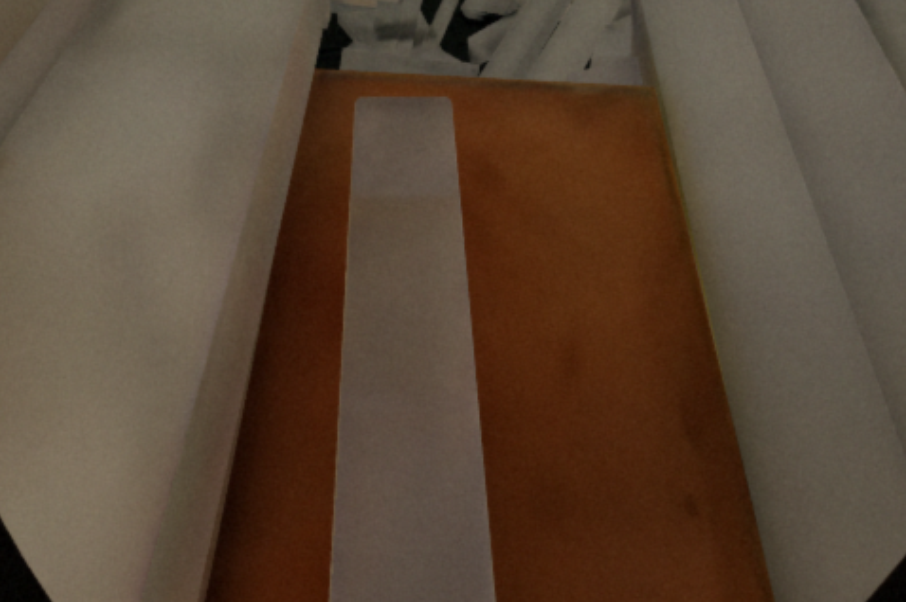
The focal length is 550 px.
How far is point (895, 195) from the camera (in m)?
0.256
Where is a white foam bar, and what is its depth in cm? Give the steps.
Pixel: (387, 549)
Edges: (337, 452), (482, 452)
Size in the image = 482 - 337 = 145 px
True size ≈ 2.9 cm
Depth = focal length × true size / size in the image = 550 × 2.9 / 145 = 11.0 cm
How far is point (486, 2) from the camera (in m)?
1.310
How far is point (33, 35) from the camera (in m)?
0.212
